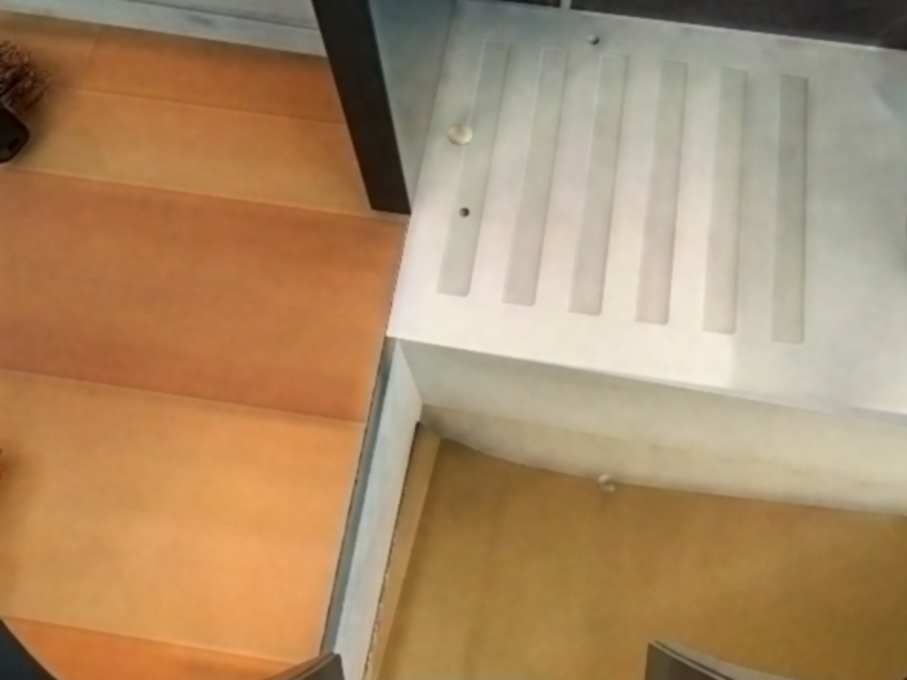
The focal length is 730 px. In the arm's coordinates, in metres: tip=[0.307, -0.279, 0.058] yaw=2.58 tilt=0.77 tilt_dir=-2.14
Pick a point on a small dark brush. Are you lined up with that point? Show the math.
Small dark brush: at (9, 143)
Spot straight below the gripper: (492, 625)
Offset right in the picture ≈ -0.138 m
Offset up in the picture ≈ 0.145 m
Picture right, in the arm's axes = (cos(yaw), sin(yaw)) = (cos(2.58), sin(2.58)) = (-0.846, 0.533)
Picture up, in the arm's axes = (-sin(yaw), cos(yaw)) = (-0.533, -0.846)
Move = offset right × picture right + offset up × picture up = -0.138 × (-0.846, 0.533) + 0.145 × (-0.533, -0.846) = (0.039, -0.196) m
Target = tip + move = (0.307, -0.279) + (0.039, -0.196) = (0.346, -0.475) m
Distance to move = √(0.039² + (-0.196)²) = 0.200 m
Lined up (within 0.02 m)? 0.200 ≥ 0.02, so no
